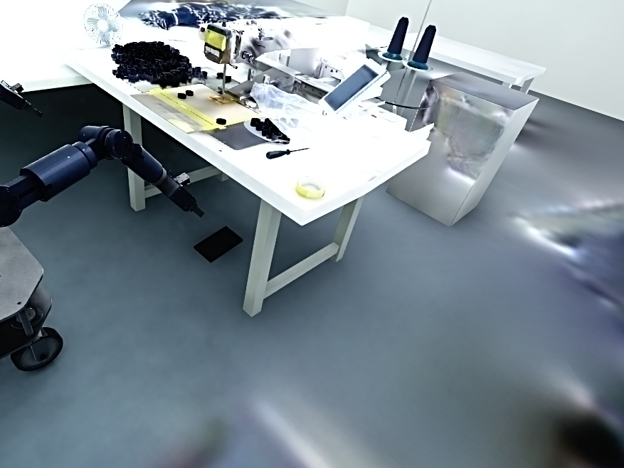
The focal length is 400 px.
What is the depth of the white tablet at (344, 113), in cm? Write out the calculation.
Physical size ≈ 32.7 cm
Opposite edges: (331, 151), (364, 62)
Size in the image = sqrt((364 - 331)^2 + (151 - 62)^2) = 95 px
Depth = focal length * physical size / size in the image = 400 * 32.7 / 95 = 137.7 cm
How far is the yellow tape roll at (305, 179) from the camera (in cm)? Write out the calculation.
Physical size ≈ 8.5 cm
Opposite edges: (296, 184), (325, 191)
Size in the image = sqrt((325 - 296)^2 + (191 - 184)^2) = 30 px
Depth = focal length * physical size / size in the image = 400 * 8.5 / 30 = 113.3 cm
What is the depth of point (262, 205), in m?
1.419
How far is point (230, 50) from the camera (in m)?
1.477
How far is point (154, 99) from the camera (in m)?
1.533
